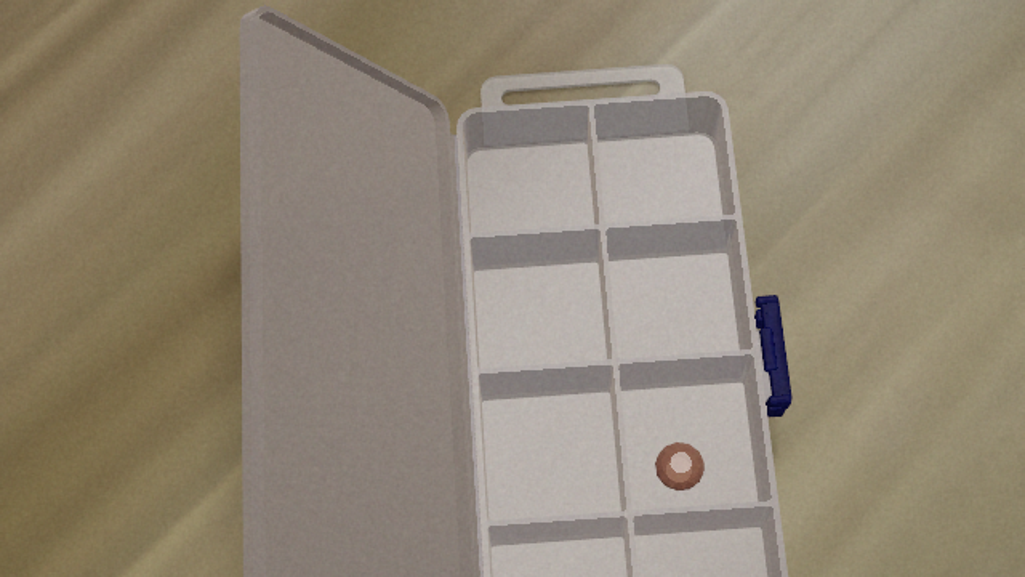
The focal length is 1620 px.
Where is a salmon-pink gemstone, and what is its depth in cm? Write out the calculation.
Position in the image: (687, 460)
Endpoints: (655, 466), (704, 466)
Apparent size = 704 - 655 = 49 px
Physical size ≈ 1.1 cm
Distance from the camera = focal length × physical size / apparent size = 1620 × 1.1 / 49 = 36.4 cm
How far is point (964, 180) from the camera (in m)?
0.396
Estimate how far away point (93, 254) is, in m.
0.395
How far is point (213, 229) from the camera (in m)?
0.396
